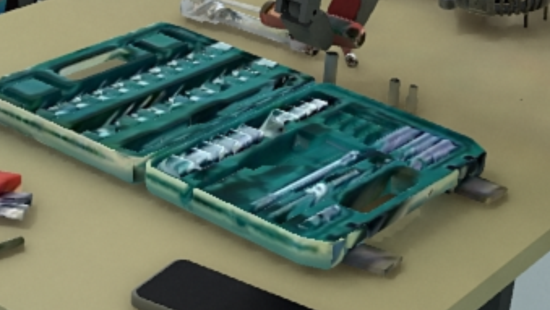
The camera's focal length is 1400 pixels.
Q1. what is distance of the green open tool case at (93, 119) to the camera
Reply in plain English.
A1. Somewhere near 1229mm.

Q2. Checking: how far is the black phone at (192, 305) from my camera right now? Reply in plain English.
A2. Roughly 994mm from the viewpoint.

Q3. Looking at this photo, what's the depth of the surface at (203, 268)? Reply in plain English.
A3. Around 1039mm.

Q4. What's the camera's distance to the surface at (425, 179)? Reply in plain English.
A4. 1168mm or so.

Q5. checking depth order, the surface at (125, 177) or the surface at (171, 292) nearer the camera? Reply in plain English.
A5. The surface at (171, 292), I think.

